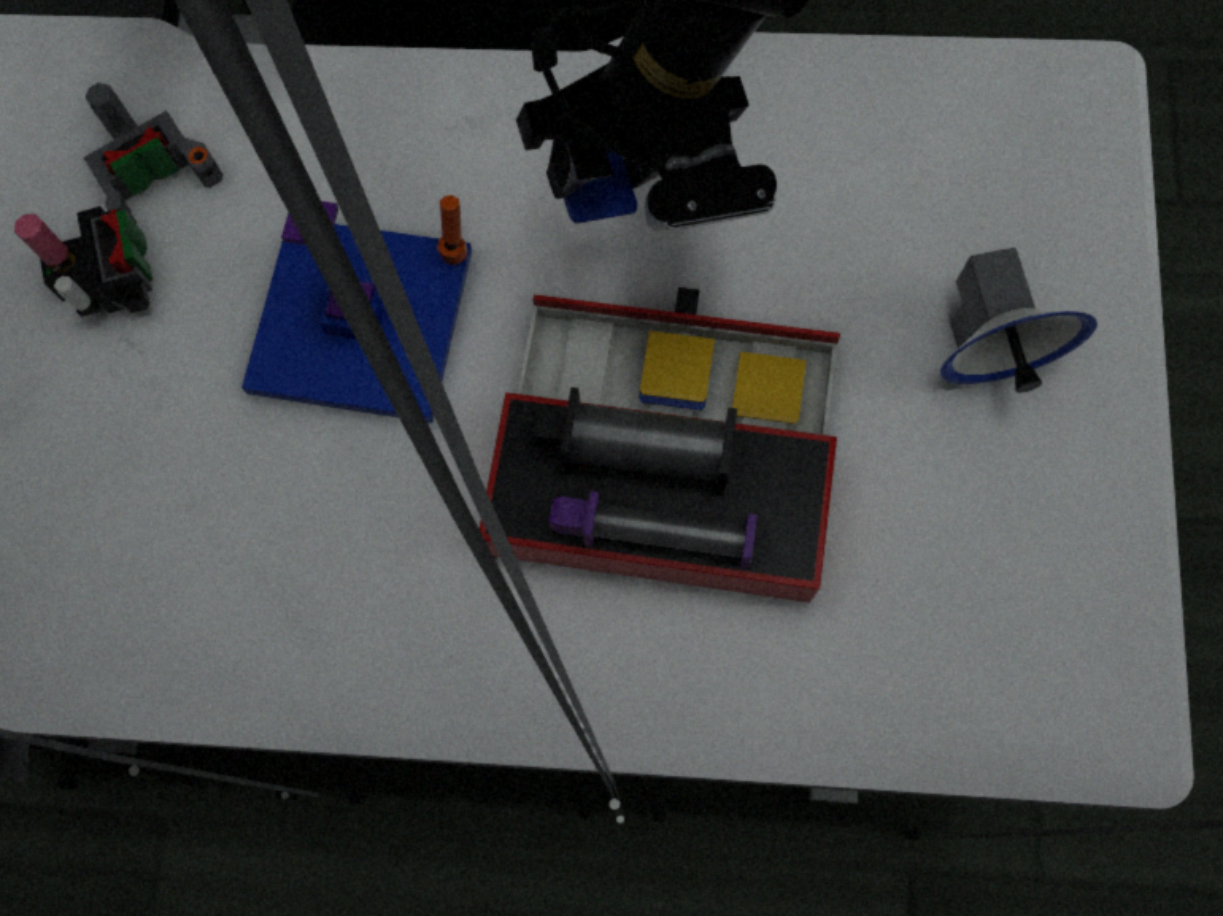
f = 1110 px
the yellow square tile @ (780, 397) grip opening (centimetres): 4.8
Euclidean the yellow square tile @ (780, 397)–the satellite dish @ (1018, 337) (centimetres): 16.5
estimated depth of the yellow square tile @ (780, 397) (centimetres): 80.3
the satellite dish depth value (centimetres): 76.1
